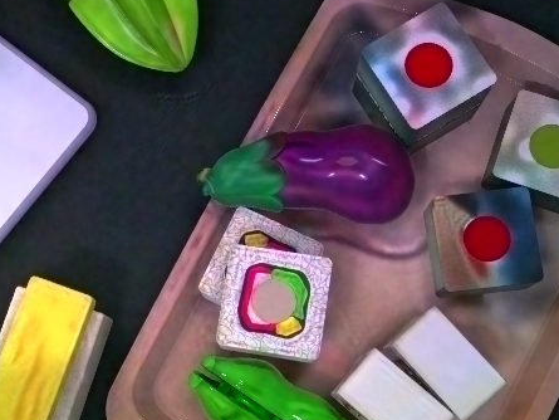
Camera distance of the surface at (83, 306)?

0.356 m

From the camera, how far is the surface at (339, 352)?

0.385 m

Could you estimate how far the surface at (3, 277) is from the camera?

0.393 m

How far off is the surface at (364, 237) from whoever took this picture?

0.395 m

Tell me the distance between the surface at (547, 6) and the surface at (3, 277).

0.252 m

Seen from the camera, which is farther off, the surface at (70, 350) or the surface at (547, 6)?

the surface at (547, 6)

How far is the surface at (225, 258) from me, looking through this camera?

0.371 m

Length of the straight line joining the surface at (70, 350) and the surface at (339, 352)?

0.105 m

